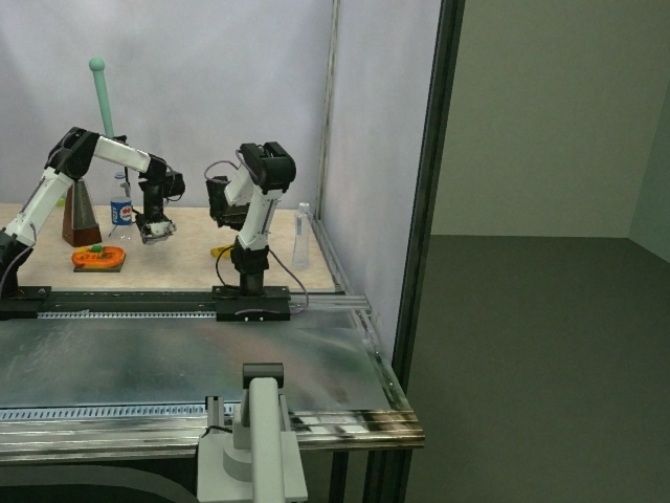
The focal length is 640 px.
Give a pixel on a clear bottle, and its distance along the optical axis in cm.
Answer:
(121, 212), 194.0 cm

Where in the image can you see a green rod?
(95, 68)

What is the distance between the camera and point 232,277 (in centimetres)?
182.5

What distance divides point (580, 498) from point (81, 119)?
2.151 meters

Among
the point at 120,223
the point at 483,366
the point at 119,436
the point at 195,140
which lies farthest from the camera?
the point at 483,366

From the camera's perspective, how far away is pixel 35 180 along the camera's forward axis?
223.8 centimetres

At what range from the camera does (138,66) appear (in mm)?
2158

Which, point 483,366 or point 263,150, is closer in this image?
point 263,150

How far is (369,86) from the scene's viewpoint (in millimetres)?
1769

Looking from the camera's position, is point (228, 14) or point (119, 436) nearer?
point (119, 436)

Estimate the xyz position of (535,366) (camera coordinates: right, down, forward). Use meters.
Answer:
(0.930, 0.533, 3.009)

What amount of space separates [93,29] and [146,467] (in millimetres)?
1478

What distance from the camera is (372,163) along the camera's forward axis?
1725 mm

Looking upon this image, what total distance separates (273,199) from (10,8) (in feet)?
4.012

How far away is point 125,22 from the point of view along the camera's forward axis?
2099mm

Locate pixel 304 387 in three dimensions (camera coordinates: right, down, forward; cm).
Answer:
(-6.5, 28.6, 134.7)

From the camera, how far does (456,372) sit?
289.7 centimetres

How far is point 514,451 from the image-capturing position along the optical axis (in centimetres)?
241.5

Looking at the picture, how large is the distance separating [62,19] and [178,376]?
1.373m

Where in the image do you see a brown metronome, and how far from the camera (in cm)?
[94,235], 195.9 cm
